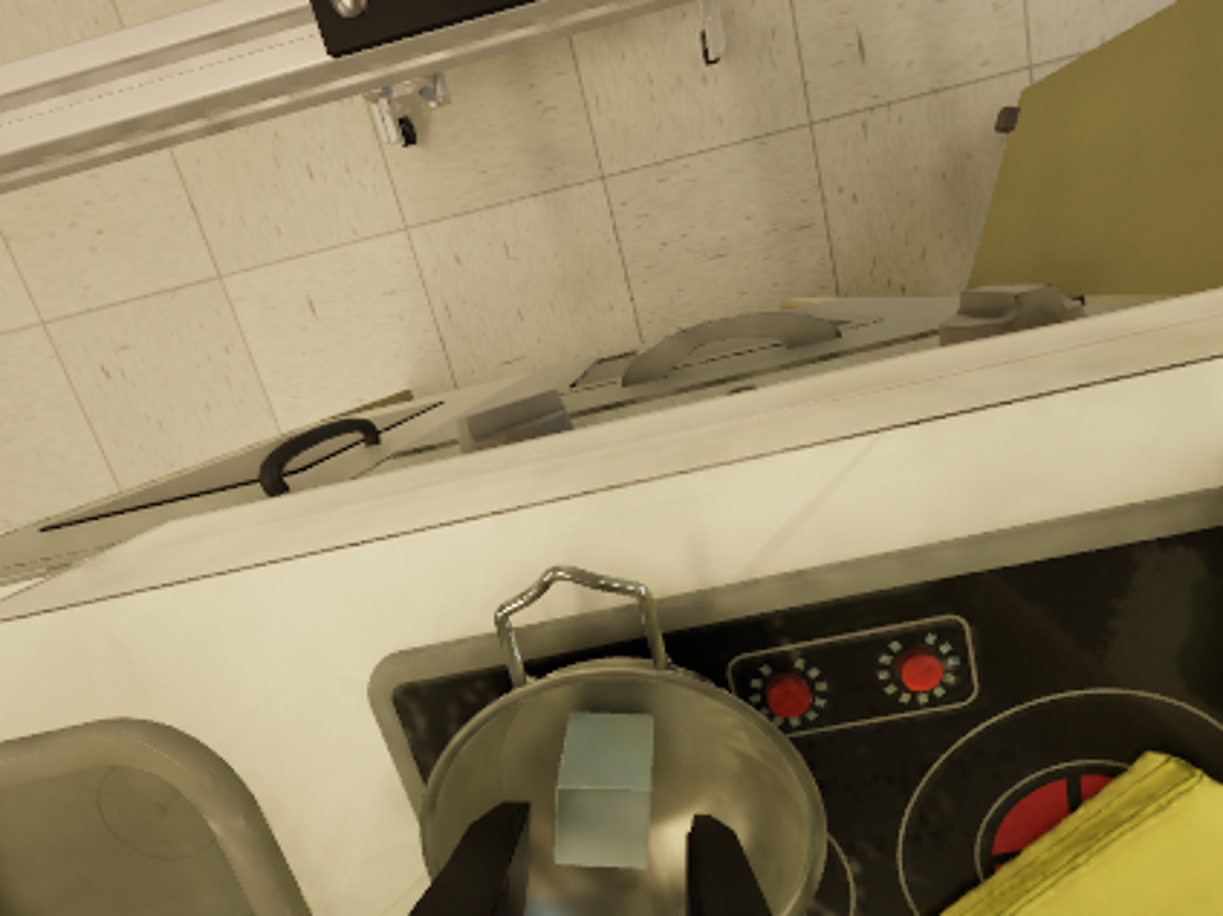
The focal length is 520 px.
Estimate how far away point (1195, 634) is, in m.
0.14
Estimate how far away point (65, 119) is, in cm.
13.5
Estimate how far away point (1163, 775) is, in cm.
14.9
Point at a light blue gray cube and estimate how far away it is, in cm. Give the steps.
Position in the image: (608, 746)
Edges: (555, 788), (650, 791)
Span in the image = √((650 - 555)² + (791 - 788)²) = 95 px
Physical span ≈ 2.3 cm
Depth = focal length · physical span / span in the image = 520 · 2.3 / 95 = 12.6 cm
